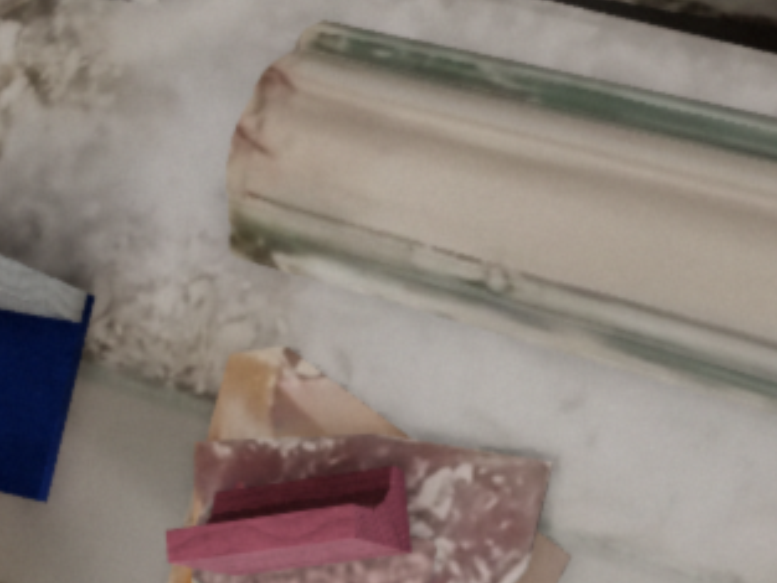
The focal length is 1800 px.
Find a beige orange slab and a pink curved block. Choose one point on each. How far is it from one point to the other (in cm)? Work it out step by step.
Beige orange slab: at (289, 385), depth ≈ 87.4 cm
Pink curved block: at (254, 544), depth ≈ 78.5 cm
Gap in the image plane ≈ 7.3 cm
Depth gap = 87.4 − 78.5 = 8.9 cm
Total distance = √(gap in the image plane² + depth gap²) = √(7.3² + 8.9²) = 11.5 cm
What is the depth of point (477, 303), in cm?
83.3
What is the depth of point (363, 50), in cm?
87.8
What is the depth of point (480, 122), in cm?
83.2
